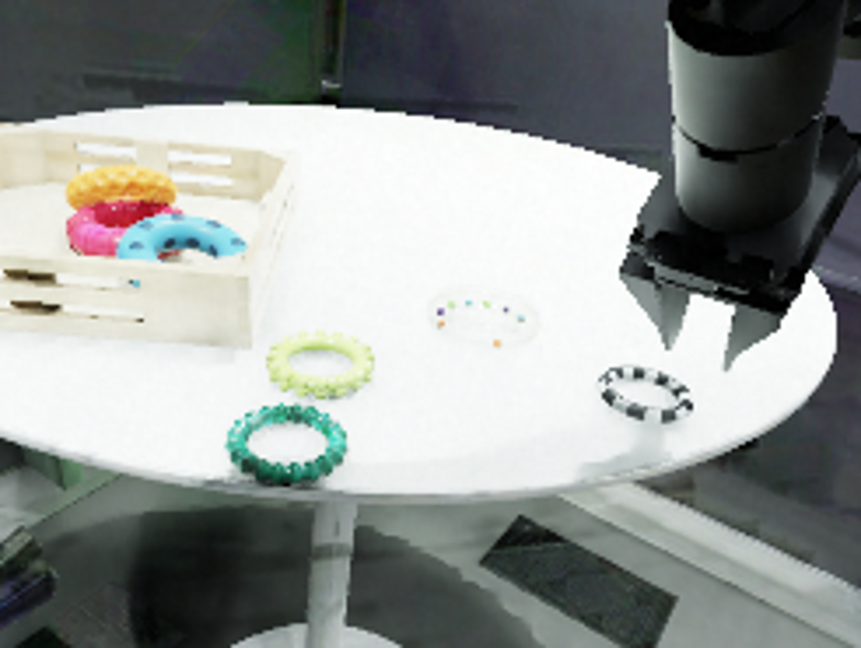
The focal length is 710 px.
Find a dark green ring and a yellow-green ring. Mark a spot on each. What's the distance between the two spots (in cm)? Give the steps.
Dark green ring: pixel (327, 467), depth ≈ 35.7 cm
Yellow-green ring: pixel (362, 376), depth ≈ 42.7 cm
Gap across the image ≈ 4.9 cm
Depth gap = 42.7 - 35.7 = 7.0 cm
Distance = sqrt(gap across the image^2 + depth gap^2) = sqrt(4.9^2 + 7.0^2) = 8.5 cm
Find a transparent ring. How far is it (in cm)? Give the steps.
Pixel: (495, 341)
Opposite edges: (427, 318), (541, 318)
Size in the image = 541 - 427 = 114 px
Physical size ≈ 8.0 cm
Depth = focal length * physical size / size in the image = 710 * 8.0 / 114 = 49.8 cm
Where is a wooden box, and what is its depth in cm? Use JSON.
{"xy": [15, 211], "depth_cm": 62.3}
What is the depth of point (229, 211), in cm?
67.3
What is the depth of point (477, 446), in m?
0.40
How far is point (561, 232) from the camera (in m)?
0.72
